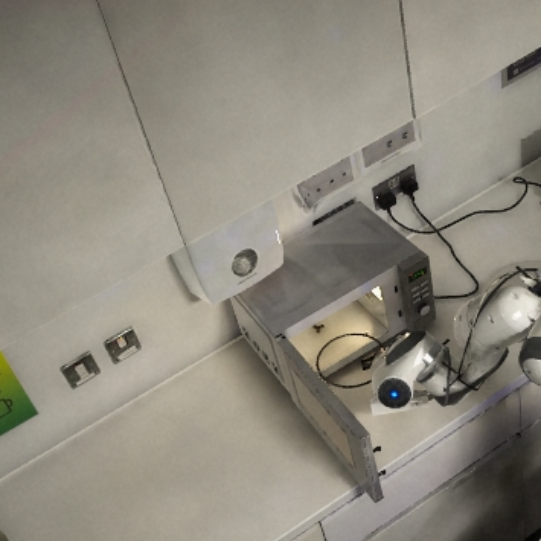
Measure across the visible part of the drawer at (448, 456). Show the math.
True span ≈ 59.1 cm
Opposite edges: (326, 539), (519, 409)
Span in pixels = sqrt((519 - 326)^2 + (539 - 409)^2) = 233 px
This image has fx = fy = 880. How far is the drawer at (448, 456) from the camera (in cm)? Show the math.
Depth = focal length * true span / span in pixels = 880 * 59.1 / 233 = 223.2 cm
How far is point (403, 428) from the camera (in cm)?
211.9
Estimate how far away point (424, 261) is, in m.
2.185
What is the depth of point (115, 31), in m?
1.516
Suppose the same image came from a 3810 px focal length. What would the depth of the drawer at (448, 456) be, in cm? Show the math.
Depth = focal length * true span / span in pixels = 3810 * 59.1 / 233 = 966.4 cm
